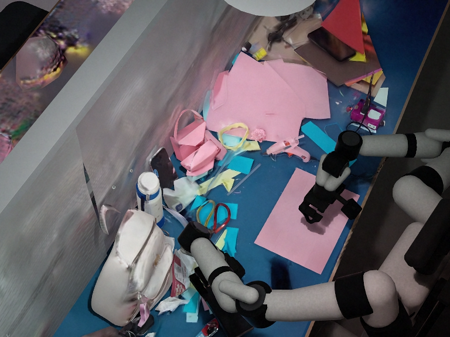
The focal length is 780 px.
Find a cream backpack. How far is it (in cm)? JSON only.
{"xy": [145, 282], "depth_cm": 194.7}
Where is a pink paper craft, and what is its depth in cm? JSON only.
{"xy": [201, 160], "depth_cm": 226.3}
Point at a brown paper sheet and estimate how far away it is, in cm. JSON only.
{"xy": [340, 76], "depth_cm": 257.8}
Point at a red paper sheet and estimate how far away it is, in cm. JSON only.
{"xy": [353, 35], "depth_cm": 267.8}
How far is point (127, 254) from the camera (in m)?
1.93
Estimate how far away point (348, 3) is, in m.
2.77
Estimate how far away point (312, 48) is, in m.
2.65
